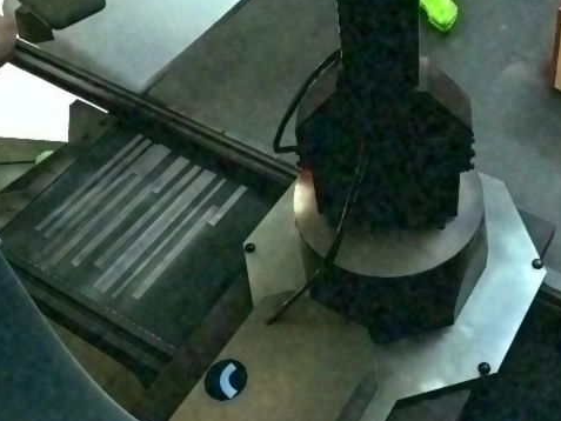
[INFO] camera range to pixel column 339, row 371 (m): 0.444
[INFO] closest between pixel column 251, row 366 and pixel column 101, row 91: pixel column 251, row 366
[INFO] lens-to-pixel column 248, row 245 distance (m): 0.556
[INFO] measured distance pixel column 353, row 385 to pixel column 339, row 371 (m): 0.012
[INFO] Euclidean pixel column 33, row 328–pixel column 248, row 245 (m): 0.249
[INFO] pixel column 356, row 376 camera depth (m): 0.440
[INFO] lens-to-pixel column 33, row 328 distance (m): 0.320
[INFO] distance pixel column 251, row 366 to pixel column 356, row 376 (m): 0.063
